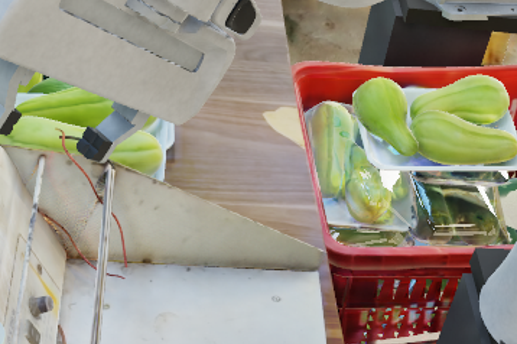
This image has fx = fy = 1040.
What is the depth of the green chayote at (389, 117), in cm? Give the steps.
True span ≈ 5.6 cm
Edges: (362, 125), (406, 113)
Span in the image = √((406 − 362)² + (125 − 113)²) = 46 px
Depth = focal length × true span ÷ span in the image = 1040 × 5.6 ÷ 46 = 126.6 cm
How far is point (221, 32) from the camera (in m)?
0.684
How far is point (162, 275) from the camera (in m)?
0.980
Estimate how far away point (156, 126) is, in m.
1.007
